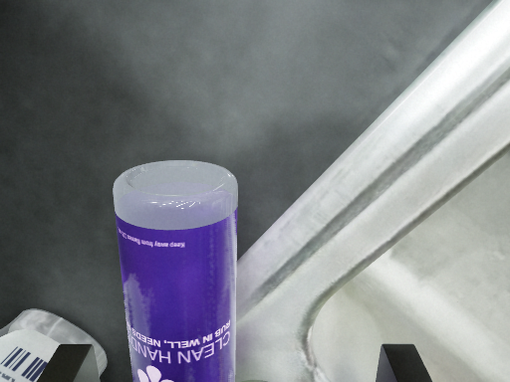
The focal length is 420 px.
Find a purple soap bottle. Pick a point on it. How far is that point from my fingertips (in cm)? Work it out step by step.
Where the fingertips would meet: pixel (238, 355), depth ~ 10.2 cm
Purple soap bottle: pixel (195, 293), depth ~ 15.4 cm
Forward = object depth - fingertip depth = 15.4 - 10.2 = 5.2 cm
Right of the fingertips ~ -1.8 cm
Down from the fingertips ~ -0.2 cm
Distance = sqrt(forward**2 + right**2 + down**2) = sqrt(5.2**2 + (-1.8)**2 + (-0.2)**2) = 5.5 cm
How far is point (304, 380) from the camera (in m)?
0.222
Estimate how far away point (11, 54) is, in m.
0.181
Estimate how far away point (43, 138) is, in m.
0.196
